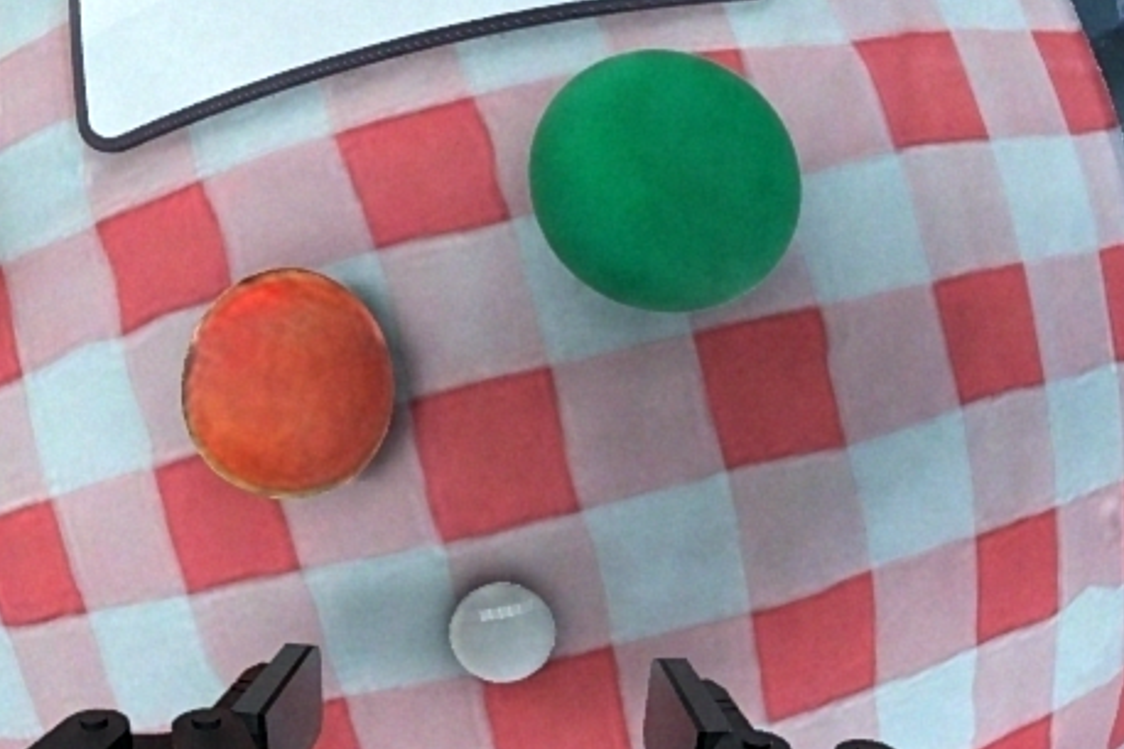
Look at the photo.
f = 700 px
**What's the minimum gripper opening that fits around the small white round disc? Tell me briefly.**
Probably around 2.9cm.

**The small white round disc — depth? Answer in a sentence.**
The small white round disc sits about 18.5cm away.

